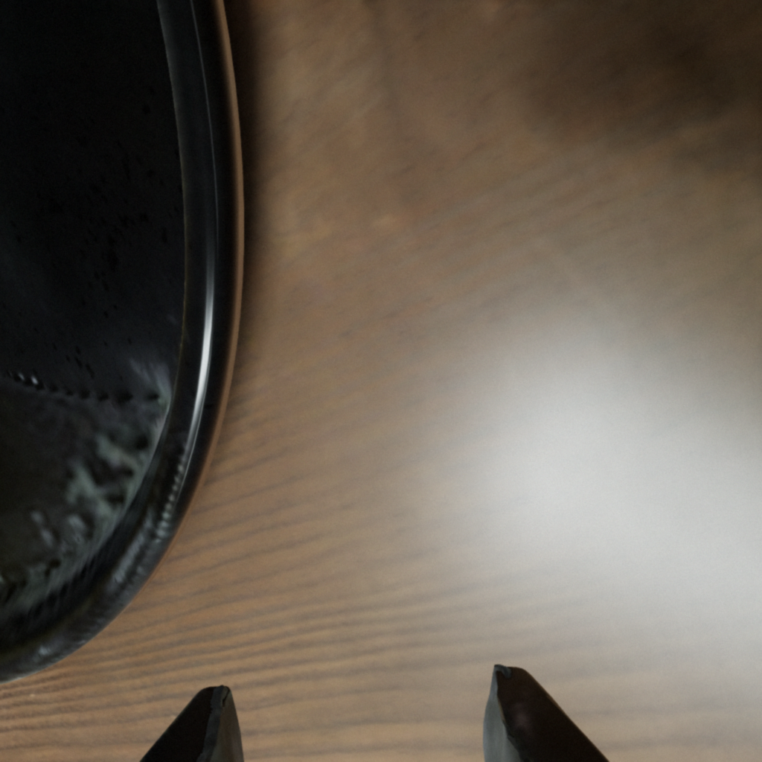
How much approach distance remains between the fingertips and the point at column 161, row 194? 107 mm
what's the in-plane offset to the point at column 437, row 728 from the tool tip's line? 18 mm right, 89 mm down
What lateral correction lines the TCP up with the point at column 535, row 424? 34 mm right
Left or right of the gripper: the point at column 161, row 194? left
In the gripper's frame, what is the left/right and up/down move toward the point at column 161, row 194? 40 mm left, 38 mm up
